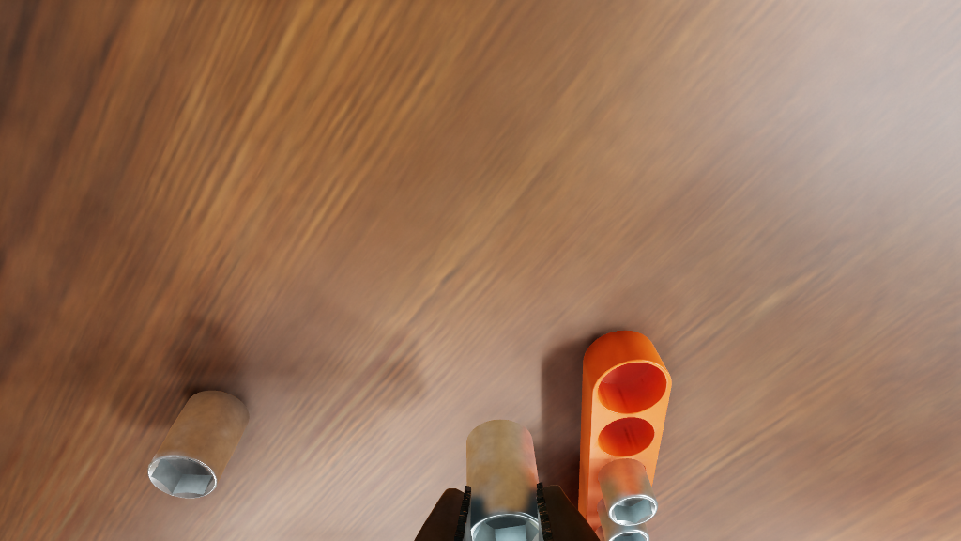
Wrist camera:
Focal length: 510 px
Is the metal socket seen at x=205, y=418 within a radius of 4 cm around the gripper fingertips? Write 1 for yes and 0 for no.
0
